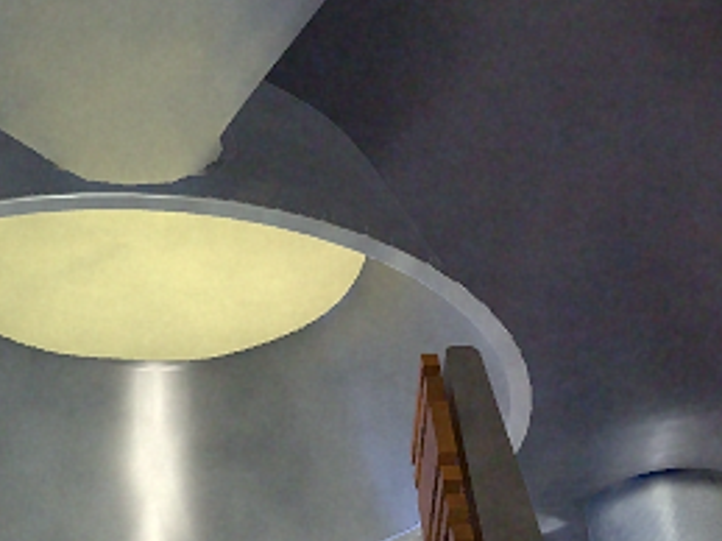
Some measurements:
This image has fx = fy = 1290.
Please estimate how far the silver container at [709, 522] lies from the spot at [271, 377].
18.8 cm
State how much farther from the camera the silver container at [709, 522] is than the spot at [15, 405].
11.3 cm
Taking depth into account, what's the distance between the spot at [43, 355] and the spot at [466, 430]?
24.6 cm
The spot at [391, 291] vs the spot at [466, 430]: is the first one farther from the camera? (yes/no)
Yes
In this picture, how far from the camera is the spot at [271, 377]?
37.1 cm
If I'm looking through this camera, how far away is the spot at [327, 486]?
35.9 cm
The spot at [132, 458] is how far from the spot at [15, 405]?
3.7 cm
